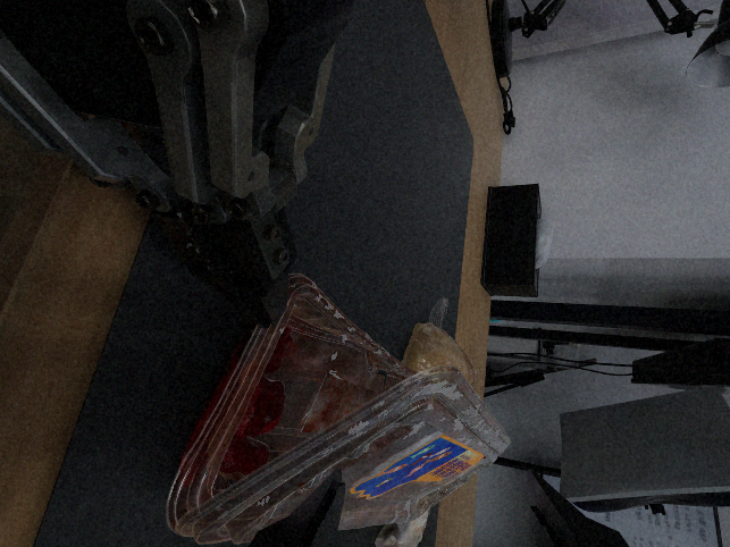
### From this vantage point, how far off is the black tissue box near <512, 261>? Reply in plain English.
The black tissue box near <512, 261> is at a depth of 0.580 m.

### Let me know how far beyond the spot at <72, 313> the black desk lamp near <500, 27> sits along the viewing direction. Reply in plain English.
The additional distance from the camera to the black desk lamp near <500, 27>, beyond the spot at <72, 313>, is 0.504 m.

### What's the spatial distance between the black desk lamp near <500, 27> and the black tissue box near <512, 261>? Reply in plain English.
The straight-line distance between the black desk lamp near <500, 27> and the black tissue box near <512, 261> is 0.465 m.

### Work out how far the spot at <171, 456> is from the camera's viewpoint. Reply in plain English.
Measured from the camera, the spot at <171, 456> is 0.148 m away.

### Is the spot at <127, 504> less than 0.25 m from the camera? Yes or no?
yes

